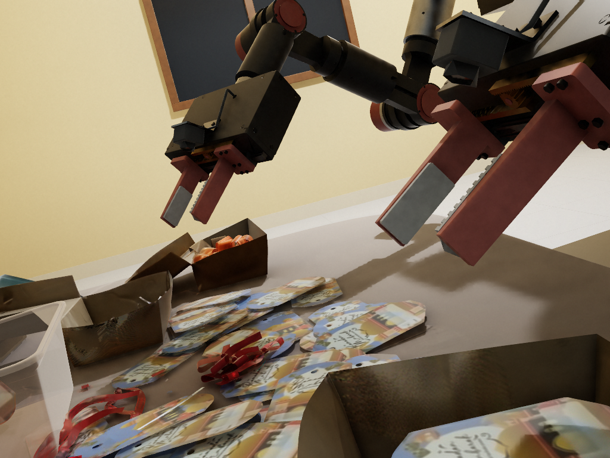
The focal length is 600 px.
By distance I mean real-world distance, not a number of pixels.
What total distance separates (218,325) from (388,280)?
7.59 inches

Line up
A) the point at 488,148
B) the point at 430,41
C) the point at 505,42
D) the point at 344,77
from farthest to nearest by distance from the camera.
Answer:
1. the point at 430,41
2. the point at 344,77
3. the point at 488,148
4. the point at 505,42

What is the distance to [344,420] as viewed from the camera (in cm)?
32.0

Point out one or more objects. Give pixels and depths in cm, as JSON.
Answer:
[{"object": "red satin bow", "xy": [227, 375], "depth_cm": 47.0}, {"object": "gift tag", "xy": [331, 290], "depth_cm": 67.5}]

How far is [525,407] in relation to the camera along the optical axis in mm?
272

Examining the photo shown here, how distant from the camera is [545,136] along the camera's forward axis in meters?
0.231

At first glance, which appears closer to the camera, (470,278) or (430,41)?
(470,278)

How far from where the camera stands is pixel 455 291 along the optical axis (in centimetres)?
57.3

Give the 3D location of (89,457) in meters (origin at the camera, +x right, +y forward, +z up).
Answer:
(-0.146, 0.404, -0.155)

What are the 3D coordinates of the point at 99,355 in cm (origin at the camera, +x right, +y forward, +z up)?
(-21.7, 63.0, -13.3)

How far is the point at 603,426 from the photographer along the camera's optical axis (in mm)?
246

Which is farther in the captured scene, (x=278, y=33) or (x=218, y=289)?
(x=218, y=289)

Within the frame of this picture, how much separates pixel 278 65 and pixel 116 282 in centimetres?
54.9

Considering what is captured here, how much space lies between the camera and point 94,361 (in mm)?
633

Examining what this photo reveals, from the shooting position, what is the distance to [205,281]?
82.1 centimetres

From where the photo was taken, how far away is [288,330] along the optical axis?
1.894ft

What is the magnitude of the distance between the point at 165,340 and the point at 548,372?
17.47 inches

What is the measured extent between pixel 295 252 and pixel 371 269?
225 millimetres
